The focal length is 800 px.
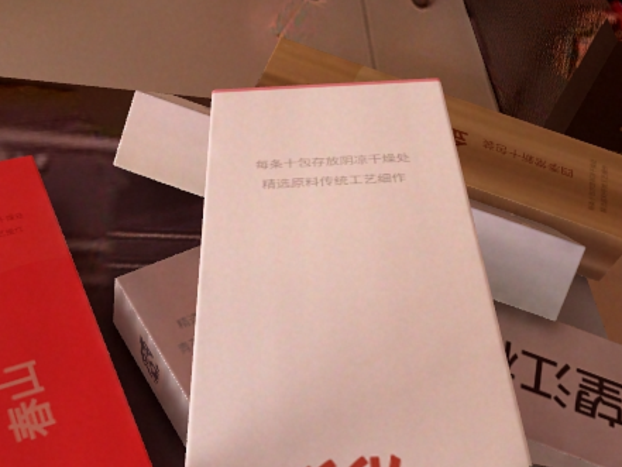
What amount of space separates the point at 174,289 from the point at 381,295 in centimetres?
22.8

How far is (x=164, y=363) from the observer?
41.9cm

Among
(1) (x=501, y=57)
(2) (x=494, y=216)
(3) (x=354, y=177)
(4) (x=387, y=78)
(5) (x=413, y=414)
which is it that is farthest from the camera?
(1) (x=501, y=57)

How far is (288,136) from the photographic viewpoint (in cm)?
29.2

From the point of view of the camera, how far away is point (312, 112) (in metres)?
0.30

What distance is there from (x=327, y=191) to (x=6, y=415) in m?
0.21

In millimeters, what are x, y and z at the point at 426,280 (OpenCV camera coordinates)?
(36, 14, 245)

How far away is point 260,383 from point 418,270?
0.203ft

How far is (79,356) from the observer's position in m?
0.41

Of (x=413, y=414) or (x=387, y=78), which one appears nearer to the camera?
(x=413, y=414)

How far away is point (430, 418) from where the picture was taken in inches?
8.42

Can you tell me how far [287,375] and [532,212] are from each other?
0.37 metres

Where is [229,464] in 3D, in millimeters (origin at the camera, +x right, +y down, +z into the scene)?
(-21, 60, 207)

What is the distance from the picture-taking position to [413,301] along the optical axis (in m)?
0.24

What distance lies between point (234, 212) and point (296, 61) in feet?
1.15

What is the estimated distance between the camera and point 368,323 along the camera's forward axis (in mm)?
235

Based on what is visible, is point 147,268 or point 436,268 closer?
point 436,268

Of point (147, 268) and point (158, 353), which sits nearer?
point (158, 353)

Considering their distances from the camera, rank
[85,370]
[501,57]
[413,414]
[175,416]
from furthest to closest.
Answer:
[501,57] → [175,416] → [85,370] → [413,414]

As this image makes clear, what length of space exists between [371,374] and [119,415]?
21.1 cm

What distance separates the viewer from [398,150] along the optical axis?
11.21 inches

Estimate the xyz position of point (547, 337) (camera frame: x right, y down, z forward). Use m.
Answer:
(0.143, 0.063, 0.484)

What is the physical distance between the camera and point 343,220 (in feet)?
0.86
